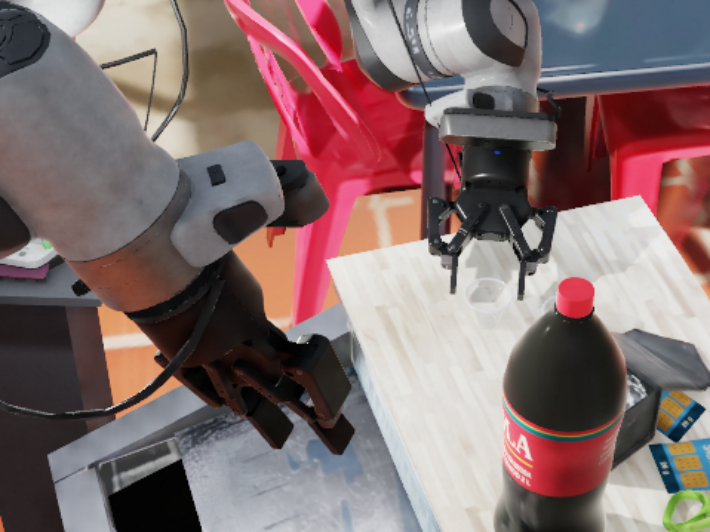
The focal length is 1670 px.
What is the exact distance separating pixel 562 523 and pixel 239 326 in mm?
540

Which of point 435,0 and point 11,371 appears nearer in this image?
point 435,0

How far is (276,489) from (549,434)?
0.484 m

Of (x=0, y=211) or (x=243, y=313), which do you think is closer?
(x=0, y=211)

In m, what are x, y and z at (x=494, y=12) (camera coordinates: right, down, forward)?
(0.148, -0.269, 1.783)

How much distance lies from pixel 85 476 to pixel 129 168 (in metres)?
0.975

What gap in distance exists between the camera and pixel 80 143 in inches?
36.60

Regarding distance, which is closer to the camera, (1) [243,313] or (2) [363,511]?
(1) [243,313]

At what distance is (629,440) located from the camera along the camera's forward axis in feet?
5.355

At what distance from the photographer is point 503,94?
1819 mm

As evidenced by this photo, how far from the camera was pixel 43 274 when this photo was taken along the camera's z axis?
1815 millimetres

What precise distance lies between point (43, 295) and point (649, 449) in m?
0.660

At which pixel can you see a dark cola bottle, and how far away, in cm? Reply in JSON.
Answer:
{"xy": [544, 443], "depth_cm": 139.0}

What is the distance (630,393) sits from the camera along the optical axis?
1.637m

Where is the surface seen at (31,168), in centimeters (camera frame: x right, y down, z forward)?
(-17.5, -5.3, 93.0)

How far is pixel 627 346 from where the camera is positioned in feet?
5.622

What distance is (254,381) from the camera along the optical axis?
106.5 cm

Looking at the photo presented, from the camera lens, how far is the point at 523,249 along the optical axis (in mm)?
1784
